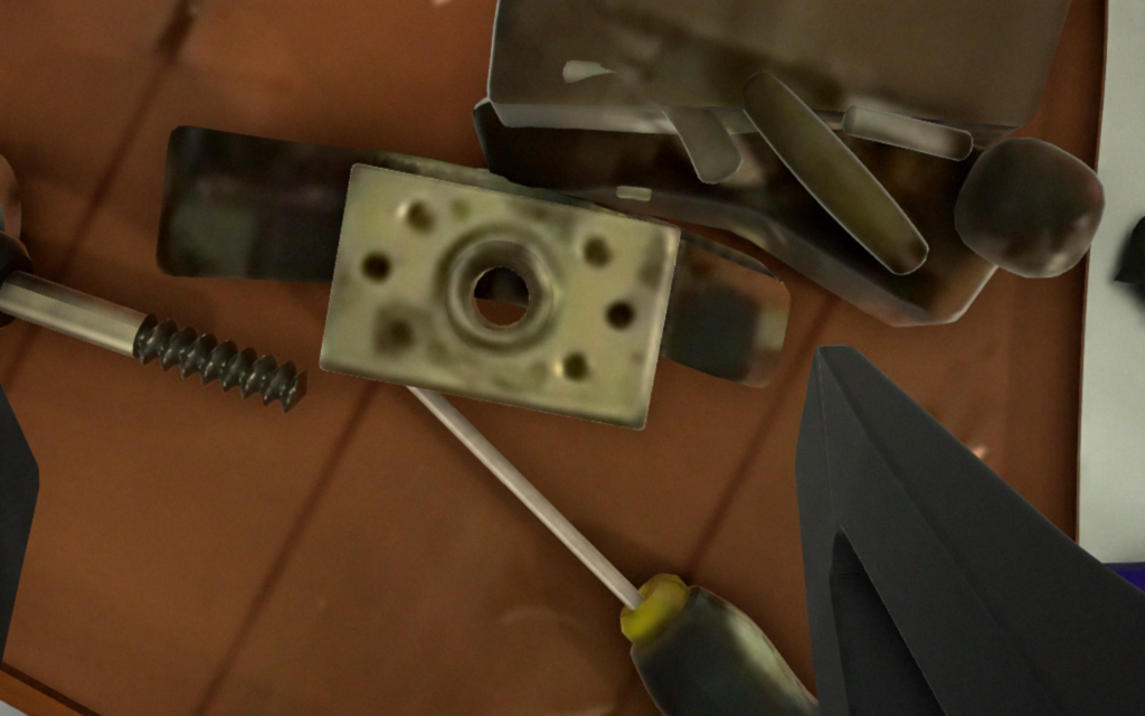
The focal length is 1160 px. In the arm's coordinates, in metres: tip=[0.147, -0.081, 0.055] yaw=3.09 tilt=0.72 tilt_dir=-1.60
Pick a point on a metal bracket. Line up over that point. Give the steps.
Metal bracket: at (412, 267)
Spot straight below the gripper: (480, 382)
Gap right in the picture ≈ -0.009 m
Gap up in the picture ≈ 0.017 m
Picture right, in the arm's axes = (cos(yaw), sin(yaw)) = (cos(3.09), sin(3.09)) = (-0.999, 0.052)
Picture up, in the arm's axes = (-sin(yaw), cos(yaw)) = (-0.052, -0.999)
Move = gap right × picture right + gap up × picture up = -0.009 × (-0.999, 0.052) + 0.017 × (-0.052, -0.999) = (0.008, -0.017) m
Target = tip + move = (0.147, -0.081) + (0.008, -0.017) = (0.155, -0.098) m
Distance to move = √(0.008² + (-0.017)²) = 0.019 m
Lined up already (within 0.02 m)? 0.019 < 0.02, so yes
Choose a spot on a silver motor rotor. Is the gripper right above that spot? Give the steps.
Silver motor rotor: at (95, 324)
Spot straight below the gripper: (480, 382)
Gap right in the picture ≈ -0.061 m
Gap up in the picture ≈ 0.009 m
Picture right, in the arm's axes = (cos(yaw), sin(yaw)) = (cos(3.09), sin(3.09)) = (-0.999, 0.052)
Picture up, in the arm's axes = (-sin(yaw), cos(yaw)) = (-0.052, -0.999)
Move = gap right × picture right + gap up × picture up = -0.061 × (-0.999, 0.052) + 0.009 × (-0.052, -0.999) = (0.060, -0.012) m
Target = tip + move = (0.147, -0.081) + (0.060, -0.012) = (0.207, -0.093) m
Distance to move = √(0.060² + (-0.012)²) = 0.061 m
Lined up (within 0.02 m)? 0.061 ≥ 0.02, so no
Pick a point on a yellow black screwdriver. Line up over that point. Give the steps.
Yellow black screwdriver: at (705, 636)
Spot straight below the gripper: (480, 382)
Gap right in the picture ≈ 0.033 m
Gap up in the picture ≈ -0.039 m
Picture right, in the arm's axes = (cos(yaw), sin(yaw)) = (cos(3.09), sin(3.09)) = (-0.999, 0.052)
Picture up, in the arm's axes = (-sin(yaw), cos(yaw)) = (-0.052, -0.999)
Move = gap right × picture right + gap up × picture up = 0.033 × (-0.999, 0.052) + (-0.039) × (-0.052, -0.999) = (-0.031, 0.041) m
Target = tip + move = (0.147, -0.081) + (-0.031, 0.041) = (0.116, -0.040) m
Distance to move = √((-0.031)² + 0.041²) = 0.051 m
Lined up already (within 0.02 m)? 0.051 ≥ 0.02, so no
